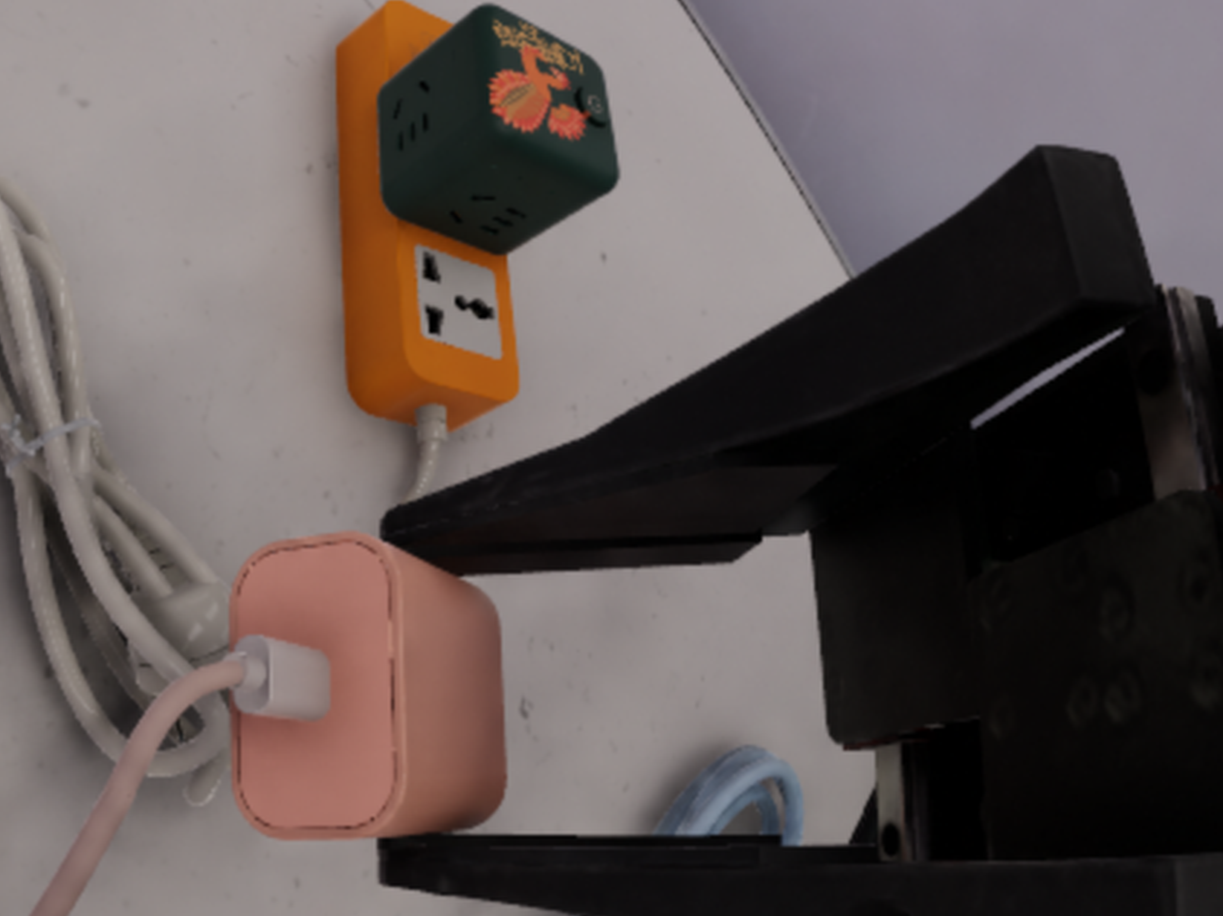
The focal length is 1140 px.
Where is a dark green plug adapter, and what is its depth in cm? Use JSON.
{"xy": [534, 108], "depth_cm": 32.0}
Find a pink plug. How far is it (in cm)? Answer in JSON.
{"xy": [346, 758], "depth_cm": 15.3}
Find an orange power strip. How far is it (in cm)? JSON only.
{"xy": [444, 334], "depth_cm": 35.8}
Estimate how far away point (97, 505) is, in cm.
26.5
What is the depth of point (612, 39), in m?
0.532
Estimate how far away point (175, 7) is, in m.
0.353
